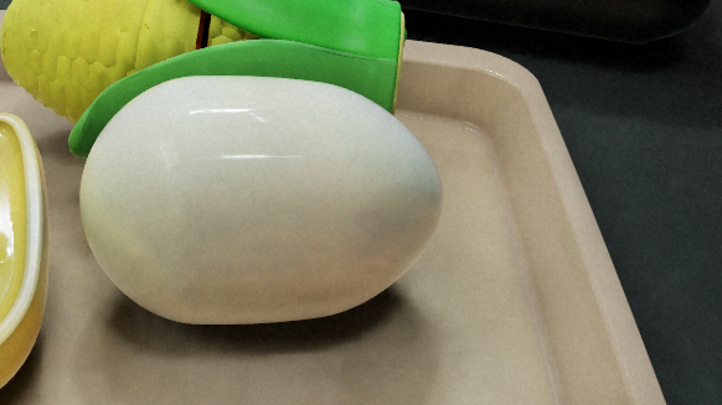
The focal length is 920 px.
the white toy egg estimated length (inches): 2.1
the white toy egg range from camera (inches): 5.0
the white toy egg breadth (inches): 1.4
